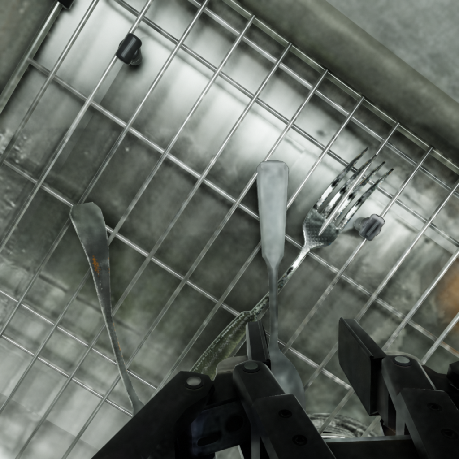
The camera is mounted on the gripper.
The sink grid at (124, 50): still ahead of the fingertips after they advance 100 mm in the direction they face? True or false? False.
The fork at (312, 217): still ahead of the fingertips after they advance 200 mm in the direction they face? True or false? False.
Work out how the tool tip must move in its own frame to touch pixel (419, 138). 87 mm right, 95 mm up and 76 mm forward.
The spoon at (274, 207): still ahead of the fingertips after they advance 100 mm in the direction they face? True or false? False.
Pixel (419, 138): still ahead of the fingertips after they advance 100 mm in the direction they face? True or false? False.
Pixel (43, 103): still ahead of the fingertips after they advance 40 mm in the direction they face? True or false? True.
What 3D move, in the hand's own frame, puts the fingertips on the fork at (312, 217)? 21 mm right, 47 mm up and 73 mm forward.
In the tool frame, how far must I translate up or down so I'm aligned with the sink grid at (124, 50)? 145 mm up.
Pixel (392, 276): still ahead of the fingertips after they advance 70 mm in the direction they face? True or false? True.
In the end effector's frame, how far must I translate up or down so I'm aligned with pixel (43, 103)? 119 mm up.
